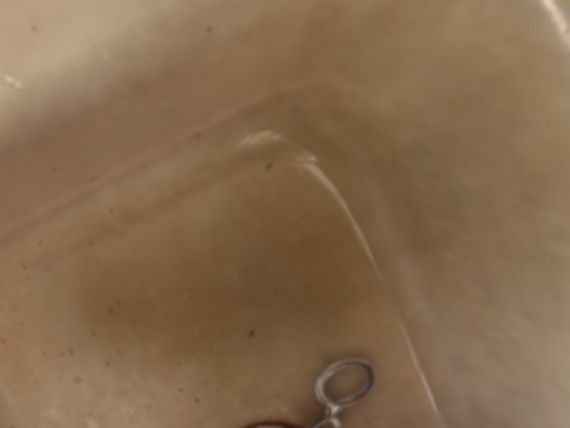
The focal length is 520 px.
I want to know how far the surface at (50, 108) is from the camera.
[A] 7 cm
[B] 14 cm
[B]

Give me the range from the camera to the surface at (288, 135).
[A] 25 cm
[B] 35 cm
[A]

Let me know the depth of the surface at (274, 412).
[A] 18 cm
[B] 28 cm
[B]

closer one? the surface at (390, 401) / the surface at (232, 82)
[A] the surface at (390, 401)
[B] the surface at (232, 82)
[B]

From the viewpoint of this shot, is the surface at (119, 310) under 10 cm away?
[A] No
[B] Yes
[A]

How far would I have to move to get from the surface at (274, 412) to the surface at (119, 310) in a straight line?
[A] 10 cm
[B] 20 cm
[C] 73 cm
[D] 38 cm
[A]

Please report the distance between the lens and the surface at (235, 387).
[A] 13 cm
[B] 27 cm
[B]

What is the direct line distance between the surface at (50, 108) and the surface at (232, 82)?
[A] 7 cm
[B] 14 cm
[A]

